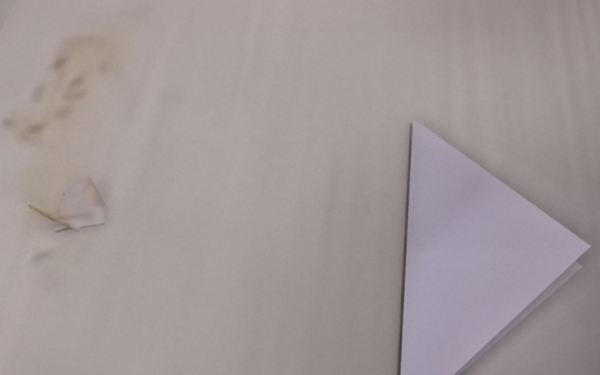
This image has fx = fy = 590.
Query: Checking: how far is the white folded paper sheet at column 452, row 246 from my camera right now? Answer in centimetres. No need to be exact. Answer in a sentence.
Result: From the viewpoint of this photo, the white folded paper sheet at column 452, row 246 is 24 cm away.
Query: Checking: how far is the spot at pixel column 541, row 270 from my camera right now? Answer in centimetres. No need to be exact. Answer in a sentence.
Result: From the viewpoint of this photo, the spot at pixel column 541, row 270 is 23 cm away.
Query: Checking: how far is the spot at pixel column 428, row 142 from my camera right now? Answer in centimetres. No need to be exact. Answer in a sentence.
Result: From the viewpoint of this photo, the spot at pixel column 428, row 142 is 28 cm away.
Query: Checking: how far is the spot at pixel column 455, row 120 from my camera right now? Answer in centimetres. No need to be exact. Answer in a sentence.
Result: From the viewpoint of this photo, the spot at pixel column 455, row 120 is 29 cm away.
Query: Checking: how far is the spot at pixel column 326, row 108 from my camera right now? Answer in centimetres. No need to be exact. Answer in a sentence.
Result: From the viewpoint of this photo, the spot at pixel column 326, row 108 is 30 cm away.
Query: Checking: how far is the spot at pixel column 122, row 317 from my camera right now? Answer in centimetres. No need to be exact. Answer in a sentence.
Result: From the viewpoint of this photo, the spot at pixel column 122, row 317 is 25 cm away.
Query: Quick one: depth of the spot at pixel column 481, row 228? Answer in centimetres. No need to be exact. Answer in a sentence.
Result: The distance from the camera to the spot at pixel column 481, row 228 is 24 cm.
